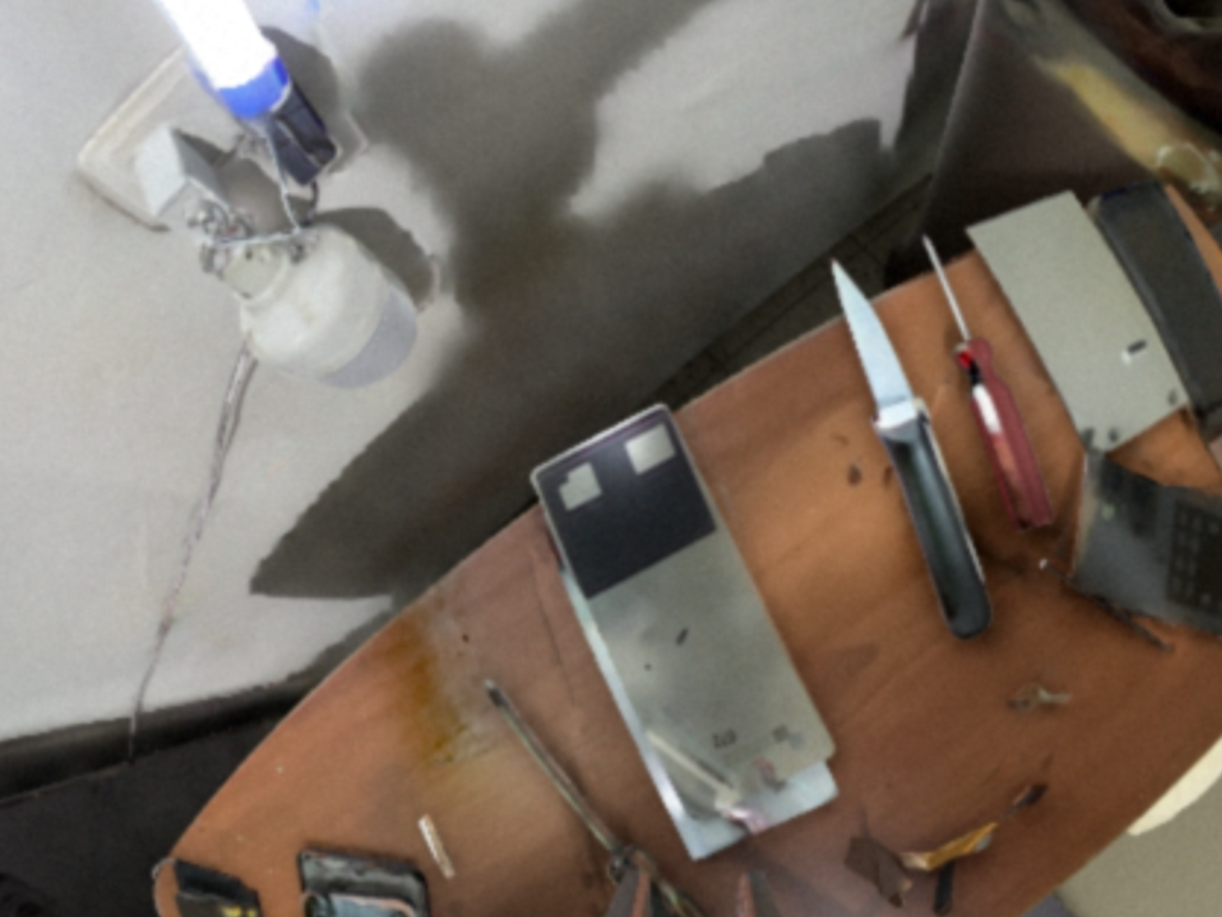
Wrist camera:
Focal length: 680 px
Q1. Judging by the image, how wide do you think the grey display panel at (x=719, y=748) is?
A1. 6.3 centimeters

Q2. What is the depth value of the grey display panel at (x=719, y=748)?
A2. 25.9 centimeters

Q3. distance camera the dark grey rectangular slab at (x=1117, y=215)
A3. 27.4 centimeters

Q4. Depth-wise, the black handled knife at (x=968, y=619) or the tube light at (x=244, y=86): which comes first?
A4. the tube light

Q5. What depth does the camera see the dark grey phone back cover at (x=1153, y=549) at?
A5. 26.3 centimeters

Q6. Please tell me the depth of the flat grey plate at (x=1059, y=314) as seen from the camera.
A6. 27.0 centimeters

